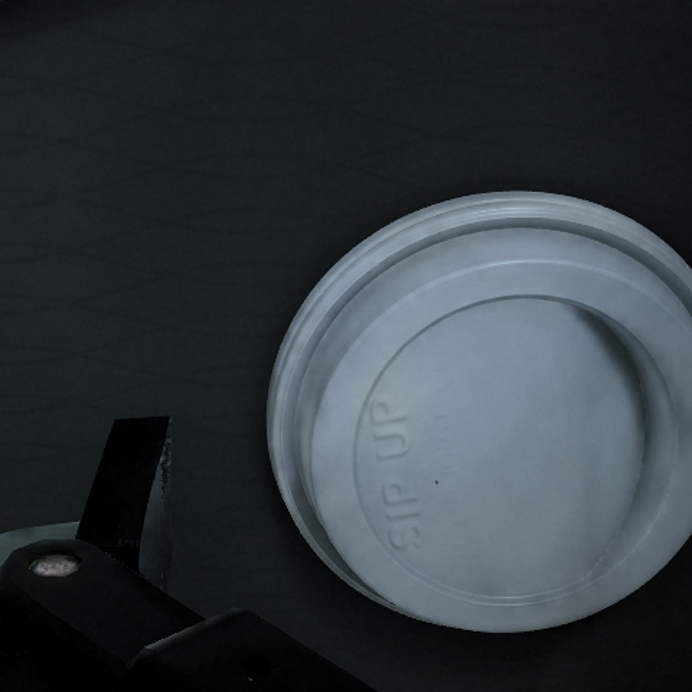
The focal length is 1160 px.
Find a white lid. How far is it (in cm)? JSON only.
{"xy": [505, 423], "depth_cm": 21.2}
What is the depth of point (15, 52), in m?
0.207
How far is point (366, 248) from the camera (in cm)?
21.5
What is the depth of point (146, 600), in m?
0.106
